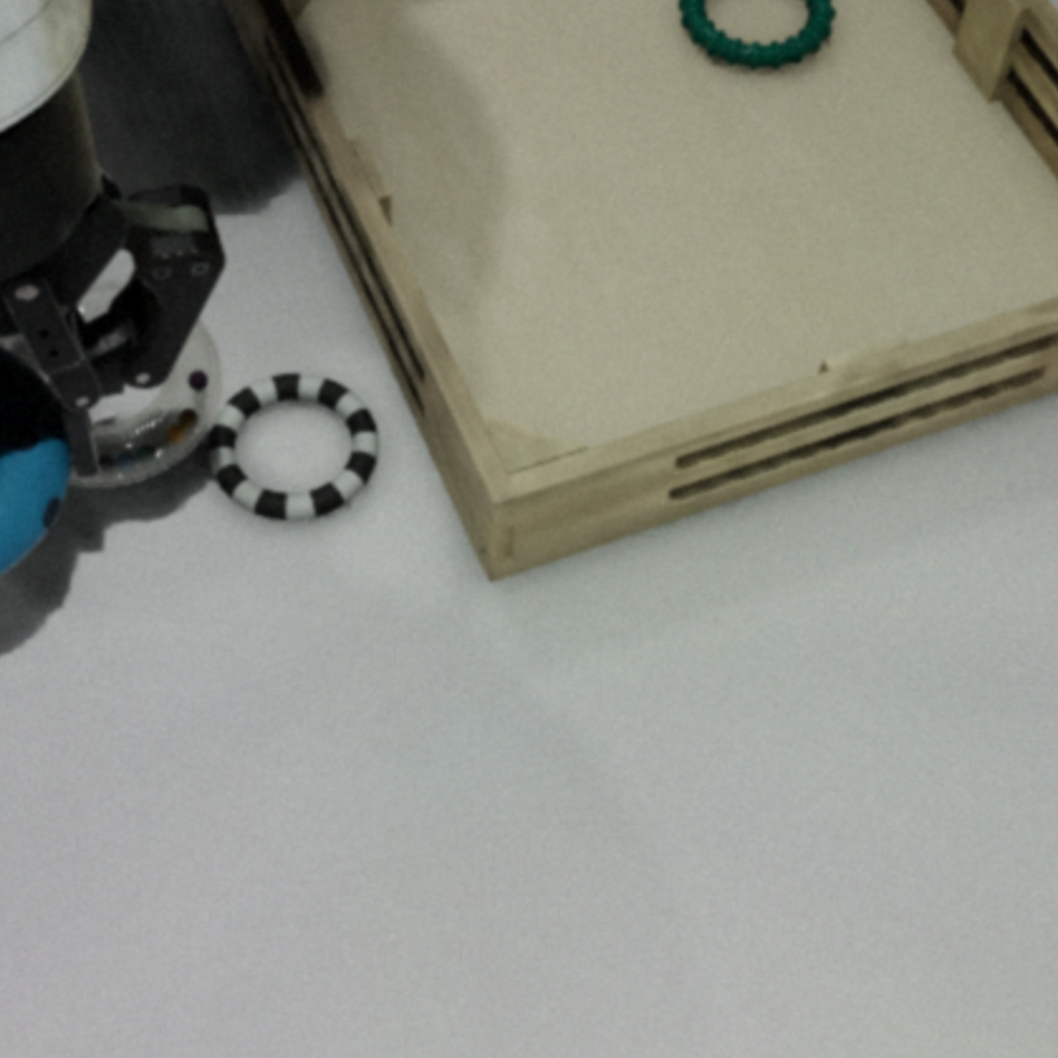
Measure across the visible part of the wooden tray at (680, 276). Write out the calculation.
Real size: about 28.9 cm
Edge pixels: (335, 248), (1052, 7)
Size in the image = sqrt((1052 - 335)^2 + (248 - 7)^2) = 756 px
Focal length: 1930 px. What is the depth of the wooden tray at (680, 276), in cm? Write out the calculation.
Distance from the camera = focal length * real size / size in the image = 1930 * 28.9 / 756 = 73.8 cm
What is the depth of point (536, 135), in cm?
76.9
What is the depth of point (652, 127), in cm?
77.1
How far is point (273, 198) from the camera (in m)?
0.757
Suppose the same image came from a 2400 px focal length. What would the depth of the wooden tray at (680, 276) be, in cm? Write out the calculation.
Distance from the camera = focal length * real size / size in the image = 2400 * 28.9 / 756 = 91.7 cm
